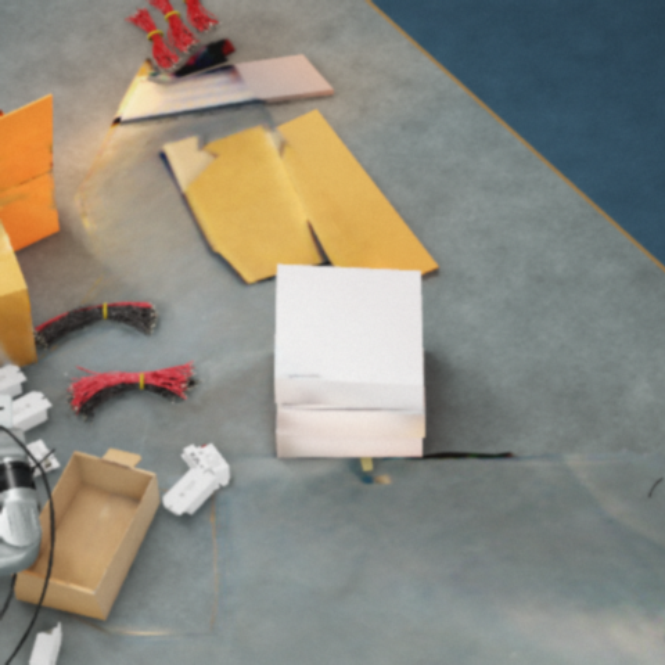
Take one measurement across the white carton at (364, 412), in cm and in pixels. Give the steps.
True span ~ 21.2 cm
Endpoints: (277, 412), (425, 412)
Span in the image = 425 - 277 = 148 px
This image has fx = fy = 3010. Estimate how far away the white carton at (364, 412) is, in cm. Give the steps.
Depth = focal length * true span / span in the image = 3010 * 21.2 / 148 = 431.2 cm
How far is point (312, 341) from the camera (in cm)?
432.6
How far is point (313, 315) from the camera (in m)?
4.36
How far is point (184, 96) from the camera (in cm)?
487.7
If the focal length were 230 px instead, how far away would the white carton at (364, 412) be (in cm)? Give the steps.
Depth = focal length * true span / span in the image = 230 * 21.2 / 148 = 32.9 cm
